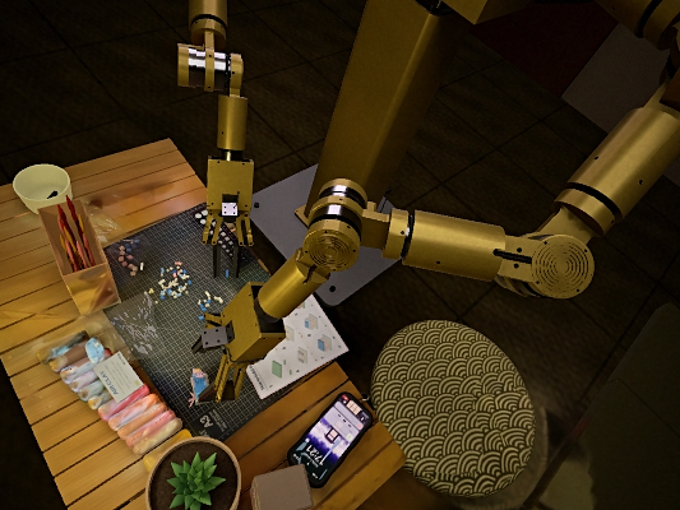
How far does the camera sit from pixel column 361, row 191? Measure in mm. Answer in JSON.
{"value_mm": 536}

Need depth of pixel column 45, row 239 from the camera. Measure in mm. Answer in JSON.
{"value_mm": 855}

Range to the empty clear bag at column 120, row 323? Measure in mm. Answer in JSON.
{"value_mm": 782}

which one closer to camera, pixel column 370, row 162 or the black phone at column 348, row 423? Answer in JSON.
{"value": "black phone at column 348, row 423"}

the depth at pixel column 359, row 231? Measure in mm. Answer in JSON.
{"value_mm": 495}

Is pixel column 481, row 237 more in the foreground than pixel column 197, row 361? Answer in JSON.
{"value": true}

